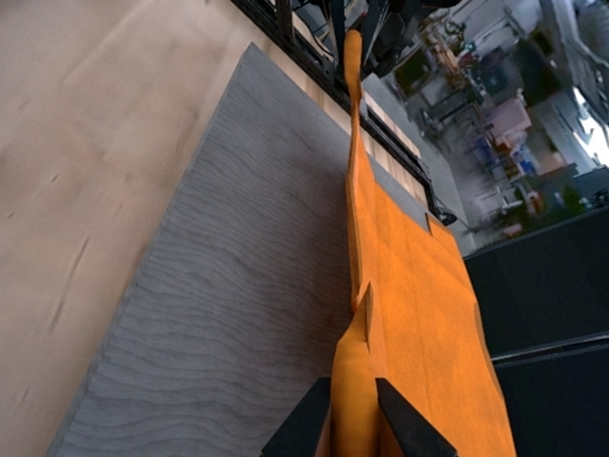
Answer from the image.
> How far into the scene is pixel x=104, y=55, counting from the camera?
I'd say 283 millimeters.
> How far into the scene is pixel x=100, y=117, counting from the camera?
I'd say 257 millimeters.
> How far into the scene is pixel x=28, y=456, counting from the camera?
I'd say 161 millimeters.
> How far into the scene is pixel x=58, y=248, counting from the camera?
I'd say 204 millimeters.
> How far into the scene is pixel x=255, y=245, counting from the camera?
I'd say 208 millimeters.
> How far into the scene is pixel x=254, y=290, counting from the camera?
I'd say 192 millimeters.
